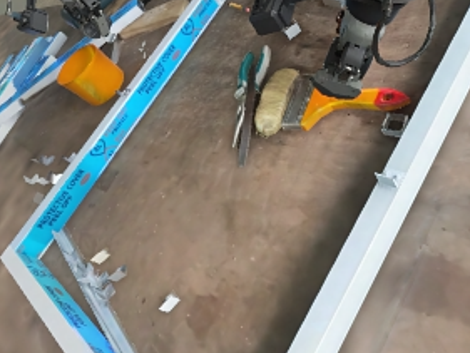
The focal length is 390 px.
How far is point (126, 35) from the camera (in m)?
1.013
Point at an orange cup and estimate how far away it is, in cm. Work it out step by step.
Position in the image: (91, 77)
Edge pixels: (76, 93), (108, 57)
Span in the image = sqrt((108 - 76)^2 + (93 - 57)^2) = 48 px
True span: about 10.9 cm
Distance from the camera = focal length * true span / span in the image = 390 * 10.9 / 48 = 88.6 cm
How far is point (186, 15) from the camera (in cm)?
82.2
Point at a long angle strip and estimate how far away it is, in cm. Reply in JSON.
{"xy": [117, 340], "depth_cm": 54.9}
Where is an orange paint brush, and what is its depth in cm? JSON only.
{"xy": [305, 109], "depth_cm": 57.2}
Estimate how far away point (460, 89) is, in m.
0.460
